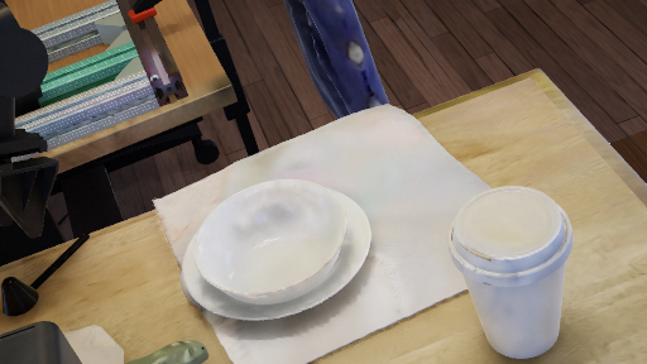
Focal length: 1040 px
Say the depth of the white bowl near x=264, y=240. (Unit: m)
The depth at the white bowl near x=264, y=240 is 0.961m.

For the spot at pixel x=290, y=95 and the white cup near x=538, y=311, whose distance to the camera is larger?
Between the spot at pixel x=290, y=95 and the white cup near x=538, y=311, the more distant from the lens is the spot at pixel x=290, y=95.

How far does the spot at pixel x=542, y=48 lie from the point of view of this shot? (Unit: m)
The range from the camera to the spot at pixel x=542, y=48 is 2.668m.

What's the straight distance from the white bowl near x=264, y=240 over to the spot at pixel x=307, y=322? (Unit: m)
The actual distance between the white bowl near x=264, y=240 and the spot at pixel x=307, y=322 is close to 0.109m.

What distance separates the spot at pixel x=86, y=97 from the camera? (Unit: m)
The distance between the lens and the spot at pixel x=86, y=97 is 1.246m.

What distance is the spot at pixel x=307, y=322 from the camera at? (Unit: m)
Measured from the camera, the spot at pixel x=307, y=322 is 0.883m away.

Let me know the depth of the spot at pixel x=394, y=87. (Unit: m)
The spot at pixel x=394, y=87 sits 2.679m from the camera.

